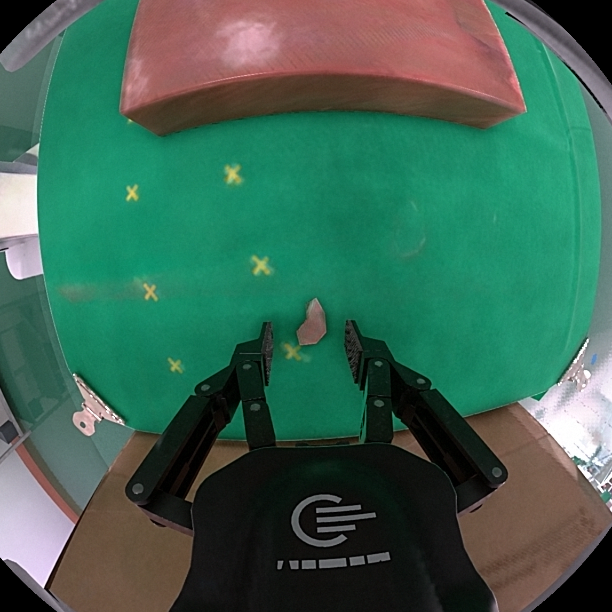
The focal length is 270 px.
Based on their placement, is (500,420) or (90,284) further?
(500,420)

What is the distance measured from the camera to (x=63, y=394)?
1.05 meters

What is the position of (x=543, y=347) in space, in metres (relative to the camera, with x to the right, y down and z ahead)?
(0.248, 0.042, 0.198)

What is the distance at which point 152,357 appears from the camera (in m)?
0.19

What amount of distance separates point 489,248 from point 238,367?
0.640 feet

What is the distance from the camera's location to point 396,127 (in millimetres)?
146

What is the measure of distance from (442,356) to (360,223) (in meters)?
0.12

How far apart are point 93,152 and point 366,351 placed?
244mm

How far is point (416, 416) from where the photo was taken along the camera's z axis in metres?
0.10

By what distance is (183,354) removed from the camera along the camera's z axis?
0.19m

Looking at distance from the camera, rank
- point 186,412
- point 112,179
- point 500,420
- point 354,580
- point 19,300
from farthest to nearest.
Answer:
point 19,300 > point 500,420 > point 112,179 > point 186,412 > point 354,580

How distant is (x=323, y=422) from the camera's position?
20.7 centimetres

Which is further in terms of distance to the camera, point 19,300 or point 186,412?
point 19,300

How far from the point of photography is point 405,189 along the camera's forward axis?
158mm

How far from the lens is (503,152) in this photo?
0.15 m

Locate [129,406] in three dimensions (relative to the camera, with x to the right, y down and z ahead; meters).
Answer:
(-0.165, 0.095, 0.200)

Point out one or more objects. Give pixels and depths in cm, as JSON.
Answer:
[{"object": "silver bulldog clip", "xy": [570, 375], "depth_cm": 21.1}]

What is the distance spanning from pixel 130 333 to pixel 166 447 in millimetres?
146
